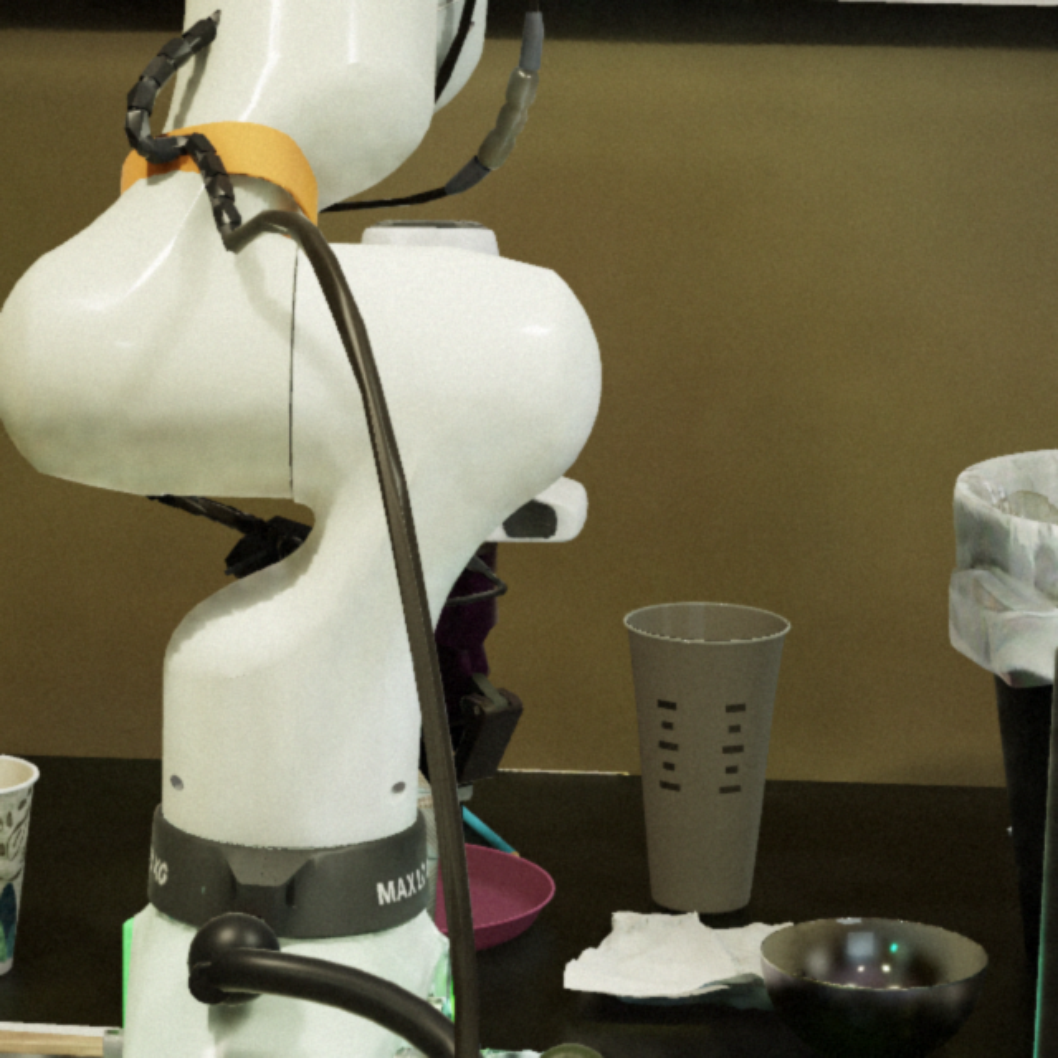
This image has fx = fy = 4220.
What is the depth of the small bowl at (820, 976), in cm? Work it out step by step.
Actual size ≈ 11.5 cm
Opposite edges: (765, 987), (983, 987)
Size in the image = 983 - 765 = 218 px
Depth = focal length × actual size / size in the image = 4220 × 11.5 / 218 = 222.6 cm
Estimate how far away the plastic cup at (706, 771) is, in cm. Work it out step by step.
Actual size ≈ 18.9 cm
Opposite edges: (706, 601), (706, 914)
Size in the image = 914 - 601 = 313 px
Depth = focal length × actual size / size in the image = 4220 × 18.9 / 313 = 254.8 cm
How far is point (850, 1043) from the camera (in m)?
2.221
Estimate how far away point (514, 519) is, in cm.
234.5
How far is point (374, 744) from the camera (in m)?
1.781
